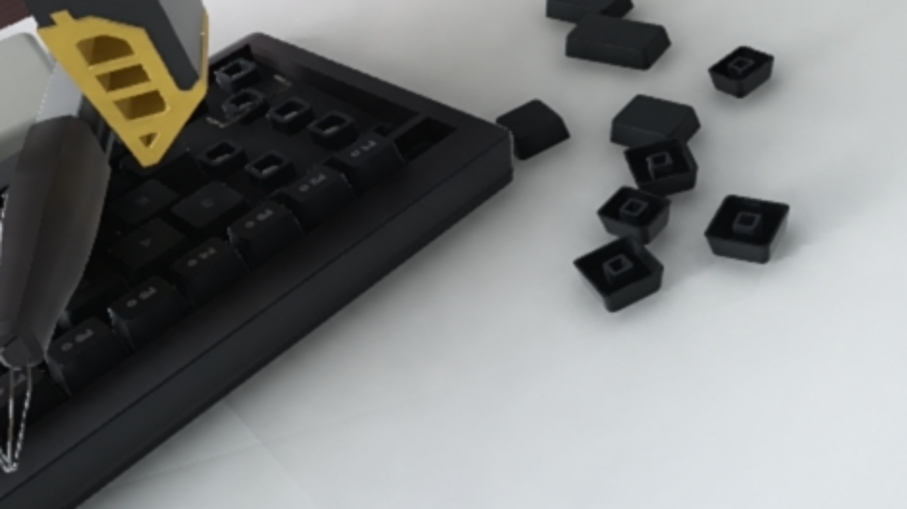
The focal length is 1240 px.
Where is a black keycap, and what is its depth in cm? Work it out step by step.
Location: (632, 265)
Endpoints: (588, 289), (653, 256)
Size in the image = √((653 - 588)² + (289 - 256)²) = 73 px
Real size ≈ 1.8 cm
Distance from the camera = focal length × real size / size in the image = 1240 × 1.8 / 73 = 30.6 cm
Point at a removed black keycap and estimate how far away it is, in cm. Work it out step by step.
Location: (564, 4)
Endpoints: (546, 1), (632, 1)
Size in the image = 632 - 546 = 86 px
Real size ≈ 3.0 cm
Distance from the camera = focal length × real size / size in the image = 1240 × 3.0 / 86 = 43.3 cm
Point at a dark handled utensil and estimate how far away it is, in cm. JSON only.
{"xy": [72, 153], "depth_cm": 33.0}
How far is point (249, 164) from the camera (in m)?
0.37
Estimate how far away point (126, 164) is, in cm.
36.3
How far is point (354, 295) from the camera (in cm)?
33.0
